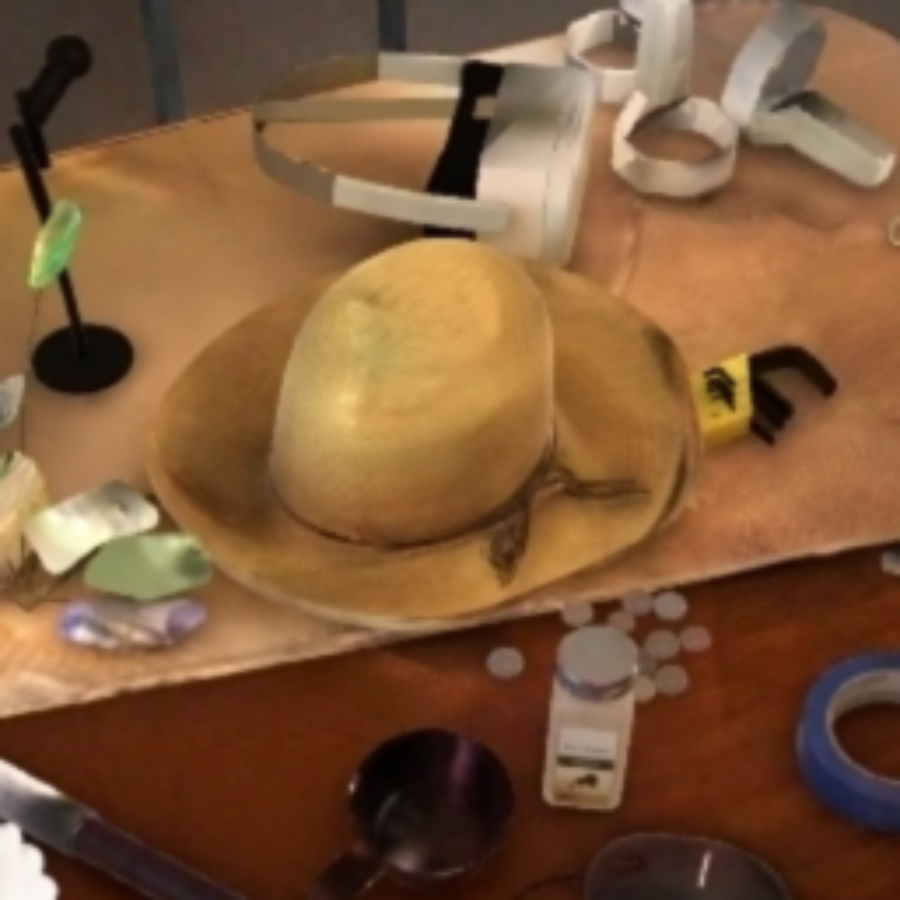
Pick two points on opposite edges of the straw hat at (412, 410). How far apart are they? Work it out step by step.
Actual span ≈ 22.3 cm
Opposite edges: (351, 266), (499, 612)
Apparent span = √((499 − 351)² + (612 − 266)²) = 376 px
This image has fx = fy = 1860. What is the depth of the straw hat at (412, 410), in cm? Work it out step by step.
Distance = focal length × actual span ÷ apparent span = 1860 × 22.3 ÷ 376 = 110.3 cm
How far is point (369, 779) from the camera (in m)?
1.005
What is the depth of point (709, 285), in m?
1.315
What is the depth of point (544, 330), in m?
1.099
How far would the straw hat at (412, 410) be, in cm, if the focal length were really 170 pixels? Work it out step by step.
Distance = focal length × actual span ÷ apparent span = 170 × 22.3 ÷ 376 = 10.1 cm
